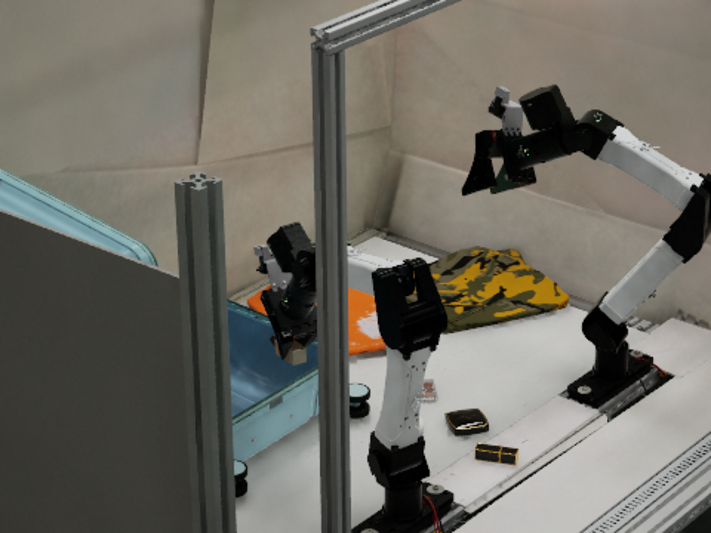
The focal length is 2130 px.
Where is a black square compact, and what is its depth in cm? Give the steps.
Position in the image: (471, 418)
Edges: (446, 424), (487, 419)
Span in the image = sqrt((487 - 446)^2 + (424 - 419)^2) = 41 px
Physical span ≈ 7.4 cm
Distance from the camera = focal length * physical span / span in the image = 2130 * 7.4 / 41 = 384.4 cm
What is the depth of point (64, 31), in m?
3.765
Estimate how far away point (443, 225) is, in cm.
453.1
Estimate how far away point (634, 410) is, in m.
3.879
